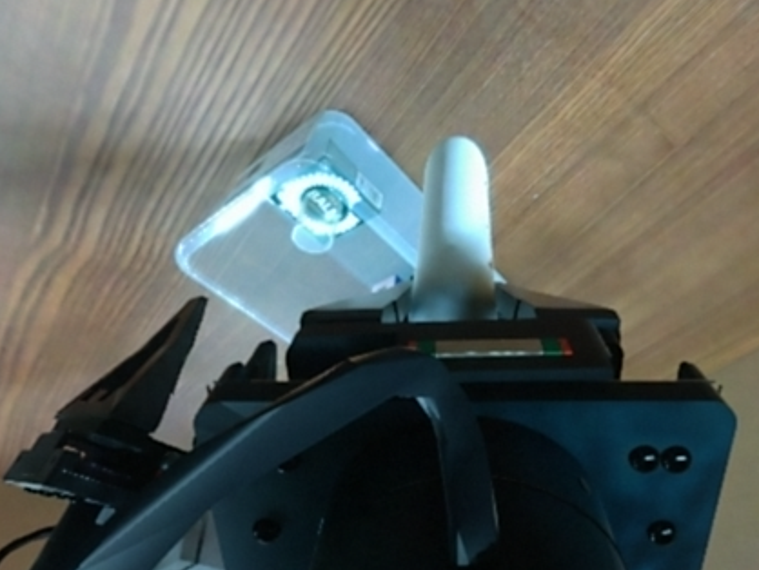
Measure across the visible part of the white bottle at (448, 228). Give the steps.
Actual size ≈ 2.6 cm
Edge pixels: (419, 228), (489, 228)
Size in pixels = 489 − 419 = 70 px
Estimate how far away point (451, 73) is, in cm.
34.8
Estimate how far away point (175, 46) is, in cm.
33.5
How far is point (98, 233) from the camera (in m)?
0.441
